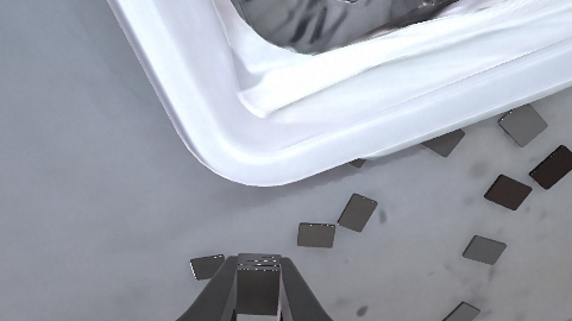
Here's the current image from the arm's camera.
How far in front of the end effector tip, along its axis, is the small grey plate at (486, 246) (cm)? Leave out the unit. 6.2
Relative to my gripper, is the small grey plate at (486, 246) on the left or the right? right
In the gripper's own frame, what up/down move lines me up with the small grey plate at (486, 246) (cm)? down 4.2
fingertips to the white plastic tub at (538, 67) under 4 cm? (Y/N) N.
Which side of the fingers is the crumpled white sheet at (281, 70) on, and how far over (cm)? right 0.8
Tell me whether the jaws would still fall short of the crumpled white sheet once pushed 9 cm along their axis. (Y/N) N.
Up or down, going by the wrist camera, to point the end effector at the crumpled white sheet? up
